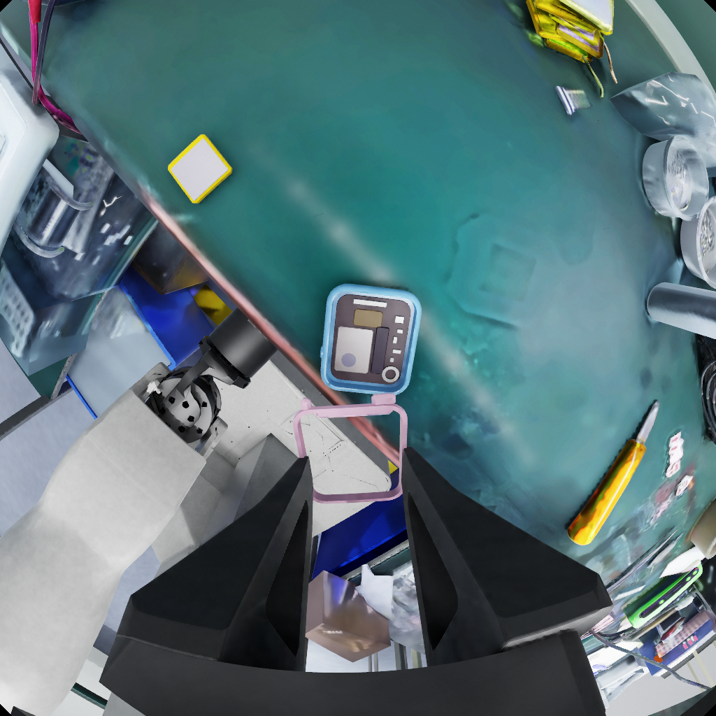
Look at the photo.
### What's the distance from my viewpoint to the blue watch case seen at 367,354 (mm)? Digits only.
146

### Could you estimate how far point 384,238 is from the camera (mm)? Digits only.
136

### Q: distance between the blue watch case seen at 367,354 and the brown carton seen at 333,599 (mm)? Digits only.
796

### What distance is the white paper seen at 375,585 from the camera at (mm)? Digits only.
744

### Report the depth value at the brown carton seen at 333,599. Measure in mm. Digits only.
684

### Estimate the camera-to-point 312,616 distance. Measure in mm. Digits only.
654

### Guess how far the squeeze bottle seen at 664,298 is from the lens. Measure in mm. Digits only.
128

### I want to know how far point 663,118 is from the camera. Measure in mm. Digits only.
89

